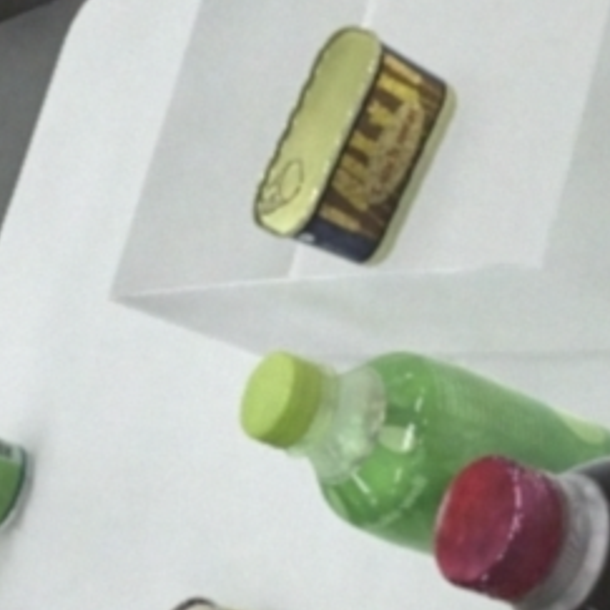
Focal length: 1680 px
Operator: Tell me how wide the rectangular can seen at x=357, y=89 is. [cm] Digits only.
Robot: 7.3
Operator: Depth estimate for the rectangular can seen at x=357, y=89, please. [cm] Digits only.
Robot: 75.8
